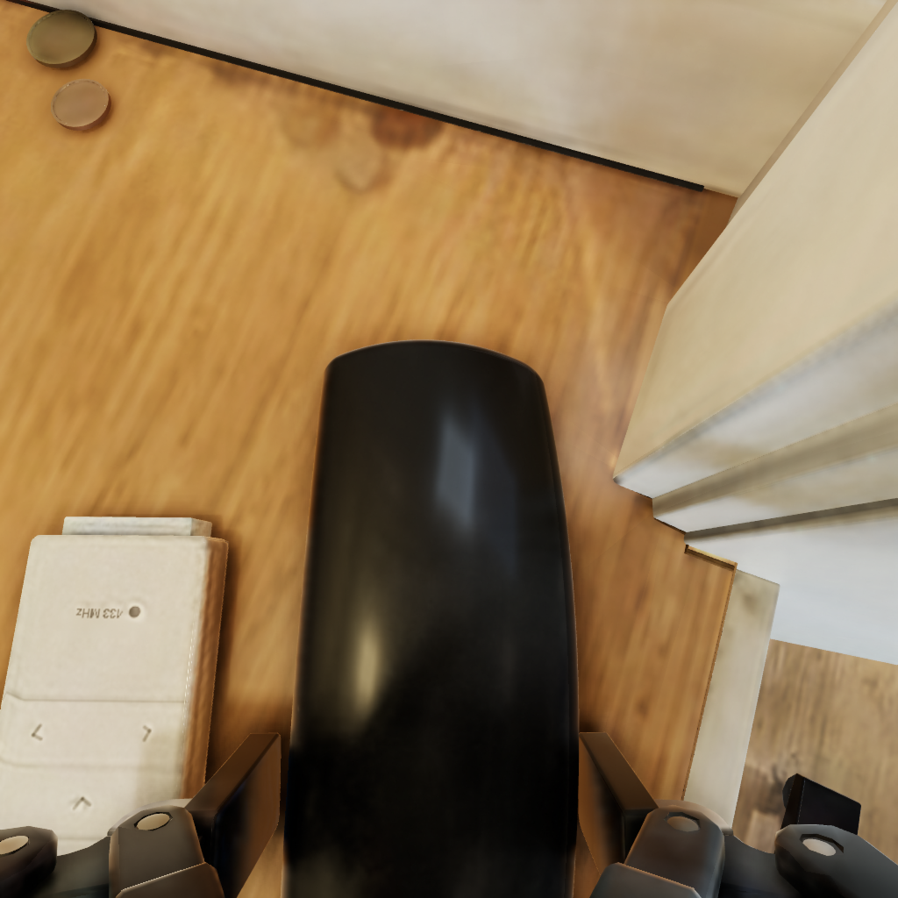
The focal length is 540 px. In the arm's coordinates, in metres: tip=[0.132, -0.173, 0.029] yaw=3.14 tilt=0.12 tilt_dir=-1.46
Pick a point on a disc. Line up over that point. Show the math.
Disc: pixel (69, 30)
Where the gripper would land: (431, 746)
Offset right in the picture ≈ -0.122 m
Offset up in the picture ≈ 0.226 m
Picture right, in the arm's axes = (cos(yaw), sin(yaw)) = (cos(3.14), sin(3.14)) = (-1.000, 0.002)
Picture up, in the arm's axes = (-sin(yaw), cos(yaw)) = (-0.002, -1.000)
Move = offset right × picture right + offset up × picture up = -0.122 × (-1.000, 0.002) + 0.226 × (-0.002, -1.000) = (0.122, -0.226) m
Goal = tip + move = (0.132, -0.173) + (0.122, -0.226) = (0.254, -0.399) m
Distance to move = √(0.122² + (-0.226)²) = 0.257 m
Already lined up (within 0.02 m)? 0.257 ≥ 0.02, so no
